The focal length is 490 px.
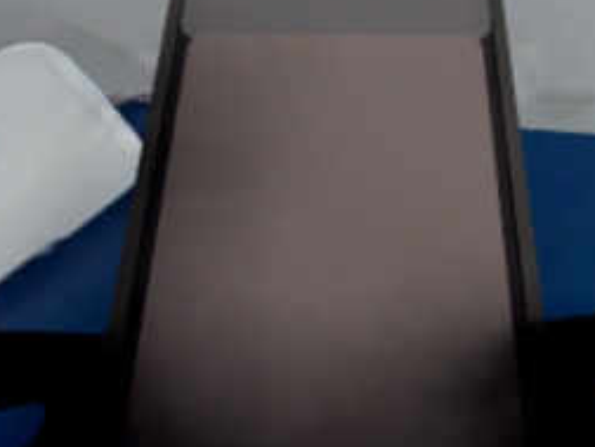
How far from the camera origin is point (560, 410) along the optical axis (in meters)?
0.071

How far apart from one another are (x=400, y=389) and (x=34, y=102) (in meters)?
0.192

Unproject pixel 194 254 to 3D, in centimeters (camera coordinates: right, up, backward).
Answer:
(-1.7, -0.6, -9.5)

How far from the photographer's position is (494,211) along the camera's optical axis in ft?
0.298

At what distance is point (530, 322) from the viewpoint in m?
0.079

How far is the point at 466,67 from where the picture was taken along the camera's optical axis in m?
0.108

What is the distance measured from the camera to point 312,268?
9.1 cm

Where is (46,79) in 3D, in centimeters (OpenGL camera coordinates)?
(-9.4, 5.4, -22.0)

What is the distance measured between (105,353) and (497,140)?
0.275 ft

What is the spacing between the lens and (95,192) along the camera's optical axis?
21.2 cm

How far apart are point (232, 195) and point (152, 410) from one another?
0.136 ft

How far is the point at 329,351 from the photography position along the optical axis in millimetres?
83

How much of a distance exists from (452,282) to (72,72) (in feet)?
0.618

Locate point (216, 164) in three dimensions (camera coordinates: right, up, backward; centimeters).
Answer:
(-1.4, 1.1, -10.4)

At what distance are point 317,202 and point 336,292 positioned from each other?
0.062 ft

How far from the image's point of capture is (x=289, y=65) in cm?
11.3

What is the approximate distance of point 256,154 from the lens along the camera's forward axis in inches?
4.08
